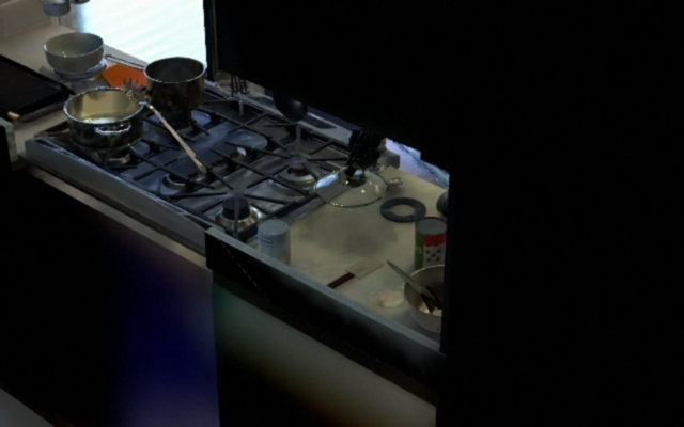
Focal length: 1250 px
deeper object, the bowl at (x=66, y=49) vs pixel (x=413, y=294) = the bowl at (x=66, y=49)
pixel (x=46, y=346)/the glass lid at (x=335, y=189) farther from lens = pixel (x=46, y=346)
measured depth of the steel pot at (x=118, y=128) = 11 ft
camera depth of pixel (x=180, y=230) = 10 ft
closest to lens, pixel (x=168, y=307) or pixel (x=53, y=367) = pixel (x=168, y=307)
